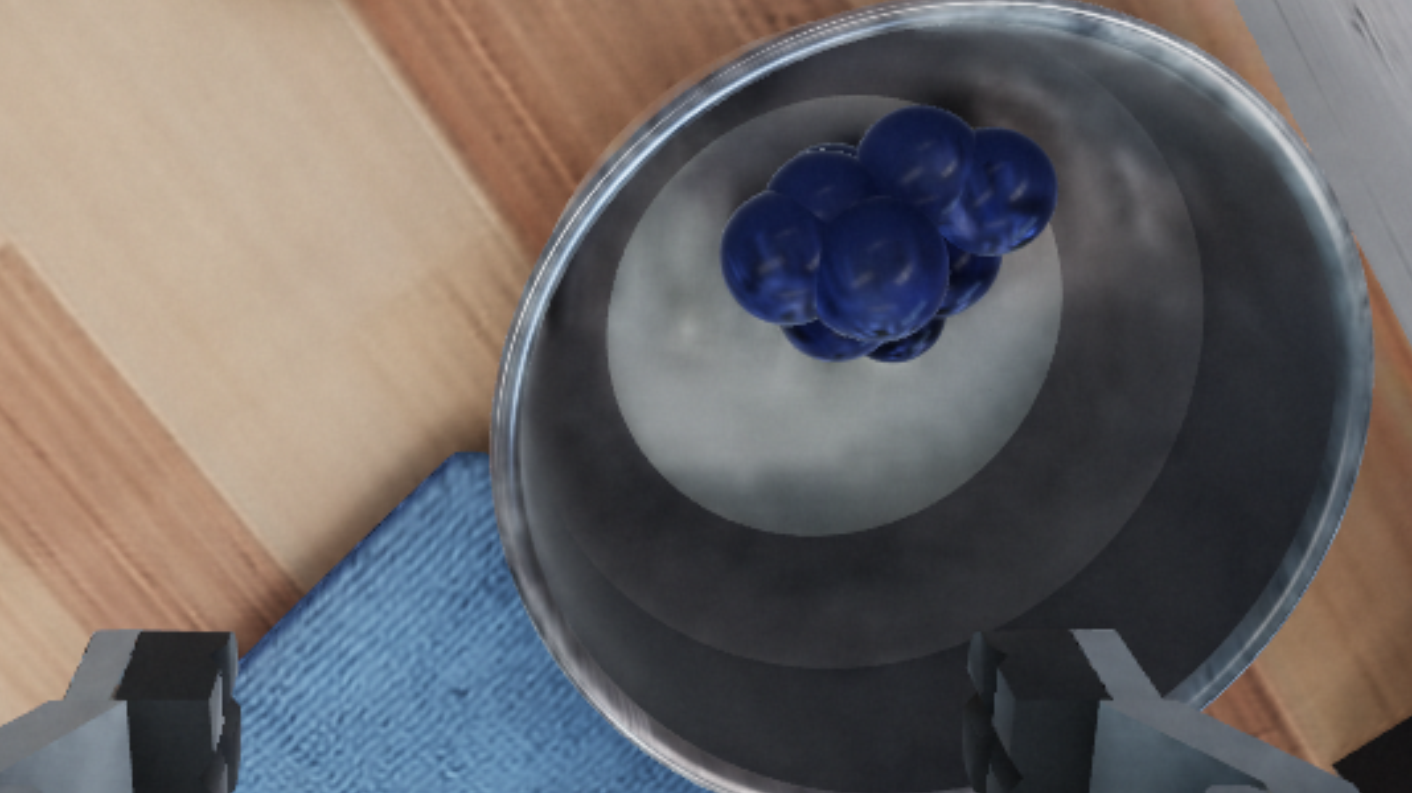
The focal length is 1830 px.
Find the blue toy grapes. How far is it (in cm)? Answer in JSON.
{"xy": [940, 220], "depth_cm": 24.9}
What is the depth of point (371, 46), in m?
0.258
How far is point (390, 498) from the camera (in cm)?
28.1
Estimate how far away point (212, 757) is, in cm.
18.0
